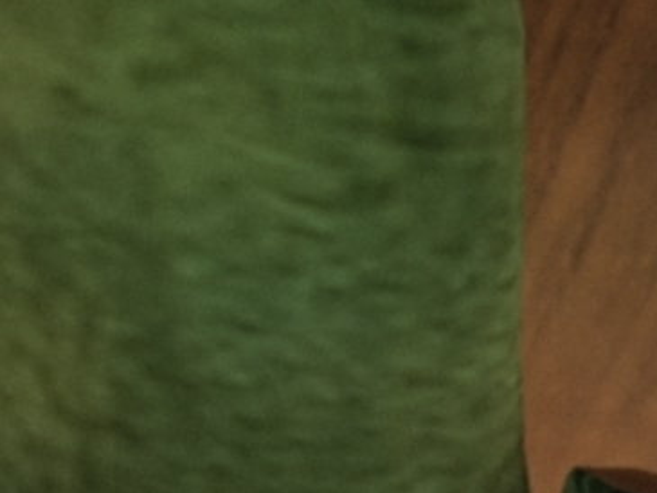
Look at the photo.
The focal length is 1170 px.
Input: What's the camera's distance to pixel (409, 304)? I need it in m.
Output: About 0.055 meters.
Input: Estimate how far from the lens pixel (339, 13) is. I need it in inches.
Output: 1.9 inches or so.
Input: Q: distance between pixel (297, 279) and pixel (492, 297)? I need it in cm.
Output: My estimate is 1.0 centimeters.
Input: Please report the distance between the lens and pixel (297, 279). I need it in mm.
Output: 53 millimeters from the camera.
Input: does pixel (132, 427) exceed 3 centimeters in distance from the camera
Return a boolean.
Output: True
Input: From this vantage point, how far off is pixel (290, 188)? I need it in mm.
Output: The camera is 51 millimeters from pixel (290, 188).
